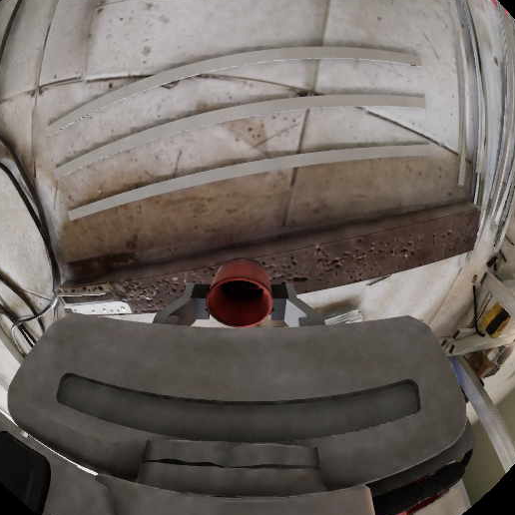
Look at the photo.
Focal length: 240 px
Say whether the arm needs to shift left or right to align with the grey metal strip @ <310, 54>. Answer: Right
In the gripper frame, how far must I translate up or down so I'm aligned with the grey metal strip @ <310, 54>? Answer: 6.9 in up
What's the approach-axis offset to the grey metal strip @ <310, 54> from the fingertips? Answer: Roughly 3.7 in
